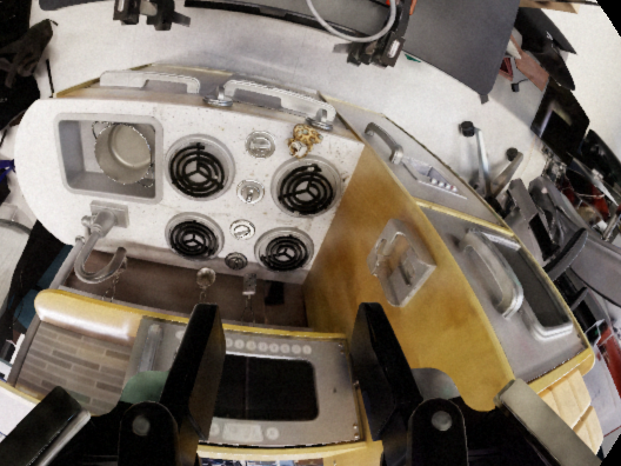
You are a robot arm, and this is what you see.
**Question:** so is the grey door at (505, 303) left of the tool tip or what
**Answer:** No.

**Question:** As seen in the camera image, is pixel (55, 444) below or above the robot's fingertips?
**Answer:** Pixel (55, 444) appears below the robot's fingertips in the camera image.

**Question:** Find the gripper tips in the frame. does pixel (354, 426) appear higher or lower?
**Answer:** Pixel (354, 426) is lower in the frame.

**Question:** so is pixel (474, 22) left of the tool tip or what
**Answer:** No.

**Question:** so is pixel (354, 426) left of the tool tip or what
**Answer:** No.

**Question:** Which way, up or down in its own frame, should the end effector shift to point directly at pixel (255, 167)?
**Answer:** Move the gripper down.

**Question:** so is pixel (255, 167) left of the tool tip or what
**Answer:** Yes.

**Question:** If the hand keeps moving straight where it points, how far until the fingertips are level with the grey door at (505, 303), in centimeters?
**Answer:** 7.5 centimeters in the pointing direction.

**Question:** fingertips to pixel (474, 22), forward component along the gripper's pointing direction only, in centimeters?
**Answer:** 21.9 centimeters in the pointing direction.

